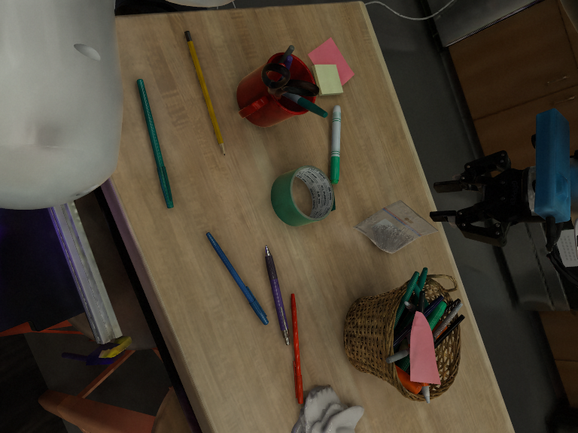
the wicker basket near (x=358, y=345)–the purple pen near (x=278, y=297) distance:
14.4 cm
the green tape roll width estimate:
9.5 cm
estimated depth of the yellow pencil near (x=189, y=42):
65.5 cm
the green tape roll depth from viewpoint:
67.9 cm
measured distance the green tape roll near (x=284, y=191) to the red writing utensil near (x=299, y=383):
26.9 cm
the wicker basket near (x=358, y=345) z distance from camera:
70.9 cm
